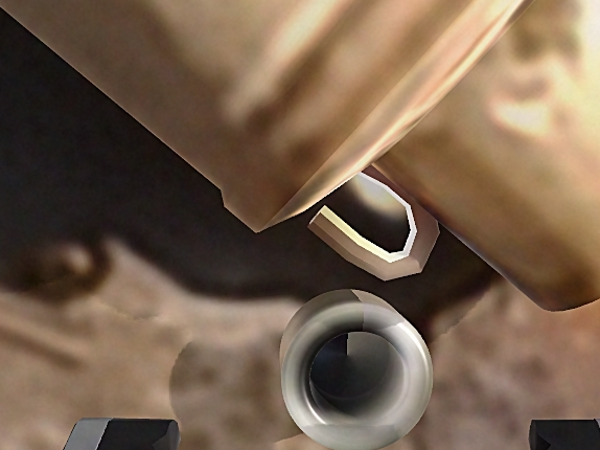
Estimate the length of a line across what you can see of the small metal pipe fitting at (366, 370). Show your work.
Physical size ≈ 2.9 cm
Edge pixels: (280, 370), (432, 370)
Apparent size = 432 - 280 = 152 px
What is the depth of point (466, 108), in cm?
10.9
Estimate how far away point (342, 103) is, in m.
0.093
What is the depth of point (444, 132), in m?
0.113
